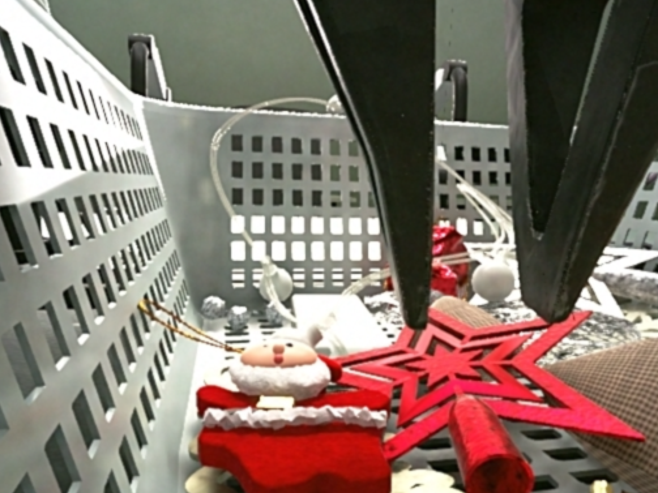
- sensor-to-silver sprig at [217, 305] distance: 20.8 cm
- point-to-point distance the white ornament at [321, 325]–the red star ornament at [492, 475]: 6.6 cm
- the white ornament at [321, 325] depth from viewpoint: 14.7 cm
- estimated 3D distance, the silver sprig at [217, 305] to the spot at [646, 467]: 16.3 cm
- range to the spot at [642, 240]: 22.7 cm
